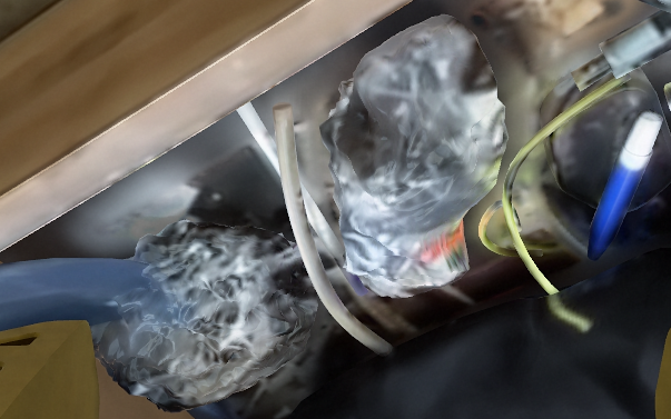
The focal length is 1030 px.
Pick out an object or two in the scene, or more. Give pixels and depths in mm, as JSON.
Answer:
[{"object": "crumpled plastic bag", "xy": [392, 158], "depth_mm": 348}]

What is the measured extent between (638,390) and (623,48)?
13.3 centimetres

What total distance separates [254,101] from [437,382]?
0.141 m

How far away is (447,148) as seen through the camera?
34.5cm

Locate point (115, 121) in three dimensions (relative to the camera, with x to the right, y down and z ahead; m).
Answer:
(-0.064, -0.026, 0.299)

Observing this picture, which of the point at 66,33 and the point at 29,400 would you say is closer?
the point at 29,400

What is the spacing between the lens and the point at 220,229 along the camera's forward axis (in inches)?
15.81

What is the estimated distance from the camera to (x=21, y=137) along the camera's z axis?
327 mm

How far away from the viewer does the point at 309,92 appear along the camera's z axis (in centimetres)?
38.3

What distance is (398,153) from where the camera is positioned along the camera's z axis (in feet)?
1.134

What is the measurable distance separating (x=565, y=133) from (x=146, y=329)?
0.180 meters

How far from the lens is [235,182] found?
40.3cm

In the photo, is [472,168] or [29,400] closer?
[29,400]

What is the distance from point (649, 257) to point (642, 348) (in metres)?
0.041

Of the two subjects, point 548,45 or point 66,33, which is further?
point 548,45

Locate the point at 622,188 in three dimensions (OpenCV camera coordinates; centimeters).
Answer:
(10.9, -0.8, 39.5)

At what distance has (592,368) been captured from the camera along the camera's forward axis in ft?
1.302

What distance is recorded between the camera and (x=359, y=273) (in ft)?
1.291
